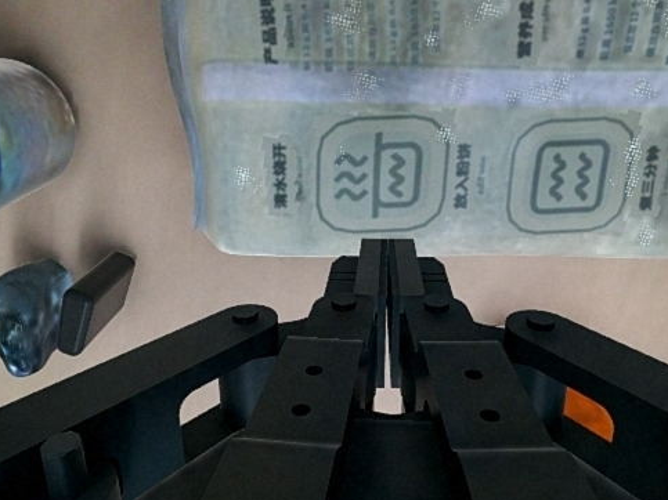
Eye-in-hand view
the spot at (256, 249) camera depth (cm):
20.9
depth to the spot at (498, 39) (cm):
17.3
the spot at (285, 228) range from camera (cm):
20.2
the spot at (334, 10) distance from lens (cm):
17.4
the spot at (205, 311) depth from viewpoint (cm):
30.5
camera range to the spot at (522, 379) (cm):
10.3
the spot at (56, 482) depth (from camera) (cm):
7.7
